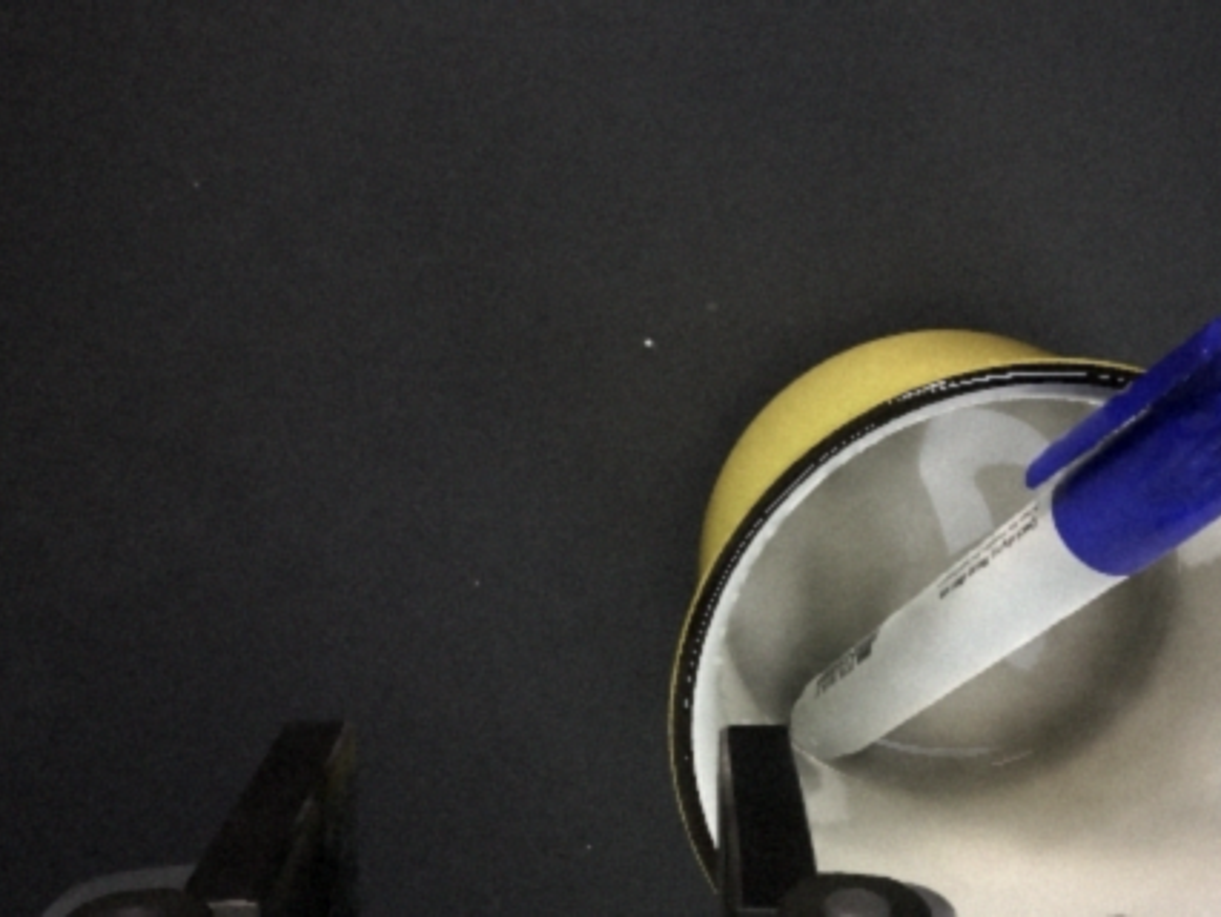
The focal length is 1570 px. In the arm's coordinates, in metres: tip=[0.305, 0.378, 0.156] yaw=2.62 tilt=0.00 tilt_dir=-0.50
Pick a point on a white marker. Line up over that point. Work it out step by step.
White marker: at (918, 669)
Spot straight below the gripper: (602, 504)
Error right in the image: about 0.050 m
Error up in the image: about -0.012 m
Image right, in the arm's axes = (cos(yaw), sin(yaw)) = (cos(2.62), sin(2.62)) = (-0.867, 0.498)
Image up, in the arm's axes = (-sin(yaw), cos(yaw)) = (-0.498, -0.867)
Move = error right * image right + error up * image up = 0.050 * (-0.867, 0.498) + (-0.012) * (-0.498, -0.867) = (-0.037, 0.035) m
Target = tip + move = (0.305, 0.378) + (-0.037, 0.035) = (0.268, 0.413) m
Distance to move = sqrt((-0.037)^2 + 0.035^2) = 0.051 m
Already lined up (within 0.02 m)? 0.051 >= 0.02, so no
